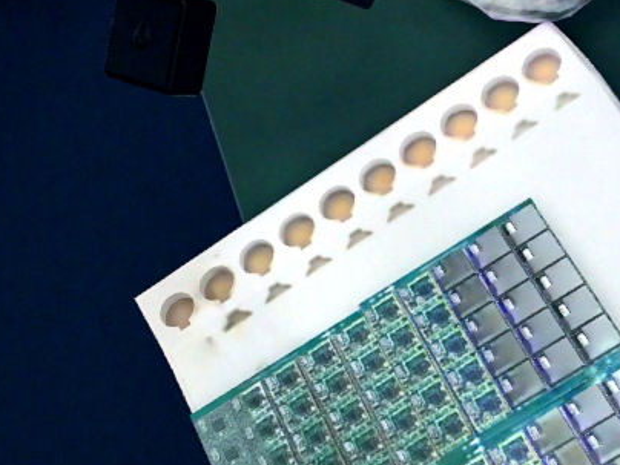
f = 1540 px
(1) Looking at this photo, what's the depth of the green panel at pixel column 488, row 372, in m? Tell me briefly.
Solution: The depth is 0.776 m.
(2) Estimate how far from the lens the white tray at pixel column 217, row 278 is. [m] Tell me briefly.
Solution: Looks like 0.887 m.
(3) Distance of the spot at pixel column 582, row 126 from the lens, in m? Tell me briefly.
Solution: Estimated at 0.828 m.
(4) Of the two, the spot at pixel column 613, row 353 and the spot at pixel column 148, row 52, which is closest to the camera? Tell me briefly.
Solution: I'd say the spot at pixel column 148, row 52.
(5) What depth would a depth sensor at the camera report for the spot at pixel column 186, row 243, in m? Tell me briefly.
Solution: Around 1.881 m.
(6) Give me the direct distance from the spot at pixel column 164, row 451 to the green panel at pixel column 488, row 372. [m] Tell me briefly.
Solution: Approximately 1.021 m.
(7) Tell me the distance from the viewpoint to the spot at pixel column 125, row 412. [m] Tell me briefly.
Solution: Approximately 1.797 m.
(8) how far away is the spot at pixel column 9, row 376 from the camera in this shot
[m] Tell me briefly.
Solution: 1.891 m, roughly.
